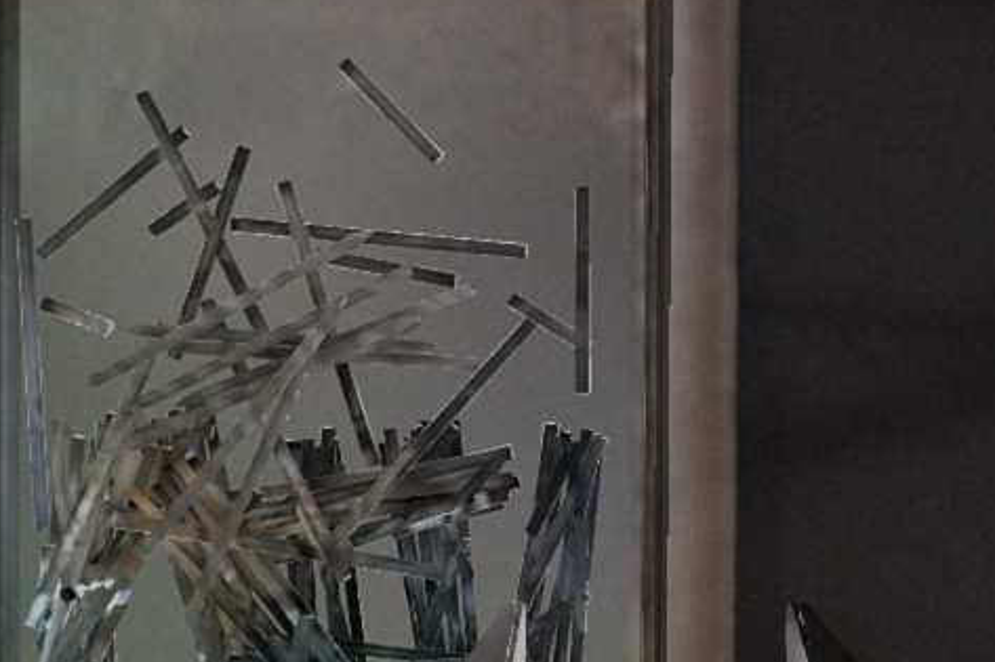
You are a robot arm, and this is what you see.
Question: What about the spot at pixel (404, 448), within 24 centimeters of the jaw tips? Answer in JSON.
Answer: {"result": true}

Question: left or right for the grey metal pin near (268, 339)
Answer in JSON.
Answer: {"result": "left"}

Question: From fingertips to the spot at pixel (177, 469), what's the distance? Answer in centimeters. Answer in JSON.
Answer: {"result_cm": 14.2}

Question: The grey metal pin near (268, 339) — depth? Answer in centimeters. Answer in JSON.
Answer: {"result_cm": 28.4}

